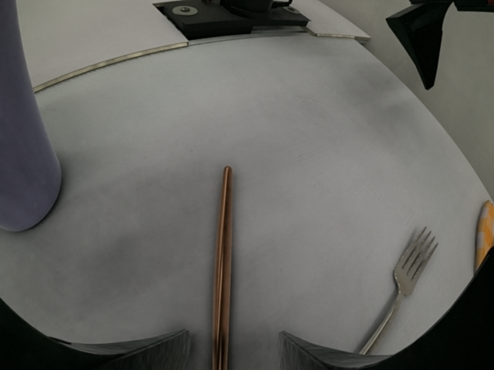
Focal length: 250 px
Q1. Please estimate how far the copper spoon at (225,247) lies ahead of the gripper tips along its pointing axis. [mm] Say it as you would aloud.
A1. Thirty-eight millimetres.

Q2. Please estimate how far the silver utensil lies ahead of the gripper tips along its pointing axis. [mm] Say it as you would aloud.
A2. Forty-seven millimetres.

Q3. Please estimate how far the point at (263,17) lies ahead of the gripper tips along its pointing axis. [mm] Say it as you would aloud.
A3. Two hundred thirty-four millimetres.

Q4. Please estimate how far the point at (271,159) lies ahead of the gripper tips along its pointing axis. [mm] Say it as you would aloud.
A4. One hundred millimetres.

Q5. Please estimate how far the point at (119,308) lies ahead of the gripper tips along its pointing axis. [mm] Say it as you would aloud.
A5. Five millimetres.

